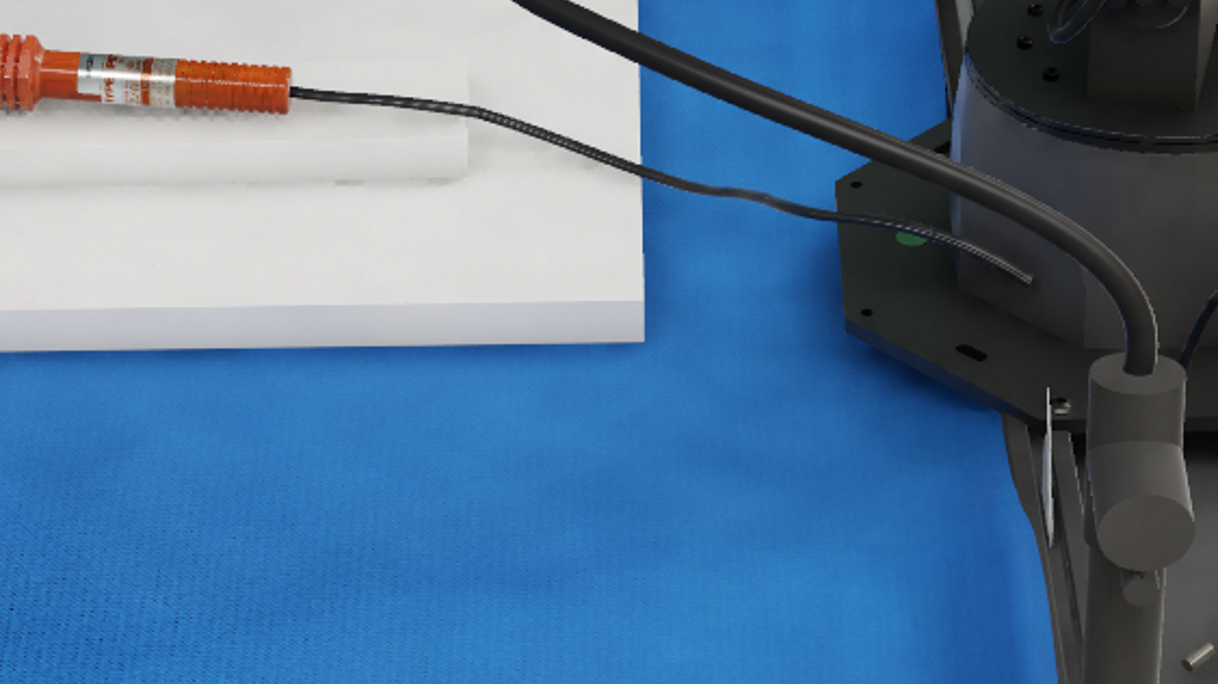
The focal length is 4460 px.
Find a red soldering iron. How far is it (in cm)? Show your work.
Pixel: (83, 76)
Endpoints: (2, 110), (8, 36)
Span in pixels = √((8 − 2)² + (110 − 36)²) = 74 px
Actual span ≈ 2.5 cm
Distance = focal length × actual span ÷ span in pixels = 4460 × 2.5 ÷ 74 = 150.7 cm
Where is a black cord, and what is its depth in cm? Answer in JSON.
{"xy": [751, 195], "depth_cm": 146.9}
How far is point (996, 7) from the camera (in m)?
1.447
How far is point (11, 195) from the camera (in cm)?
153.4
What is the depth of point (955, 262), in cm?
145.9
